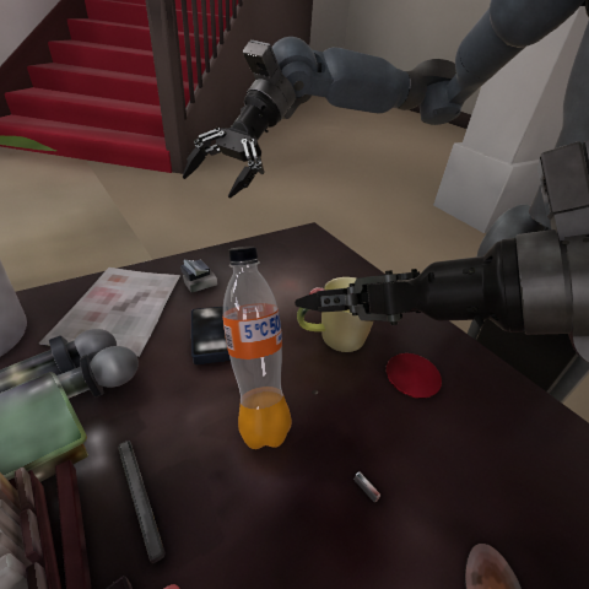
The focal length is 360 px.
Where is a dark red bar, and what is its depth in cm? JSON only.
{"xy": [69, 504], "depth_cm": 37.3}
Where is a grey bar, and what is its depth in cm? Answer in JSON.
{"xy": [147, 520], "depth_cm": 37.8}
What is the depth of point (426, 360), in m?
0.61
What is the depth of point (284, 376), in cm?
55.7
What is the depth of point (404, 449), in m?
0.48
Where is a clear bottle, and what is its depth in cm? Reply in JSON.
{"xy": [260, 381], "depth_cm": 41.4}
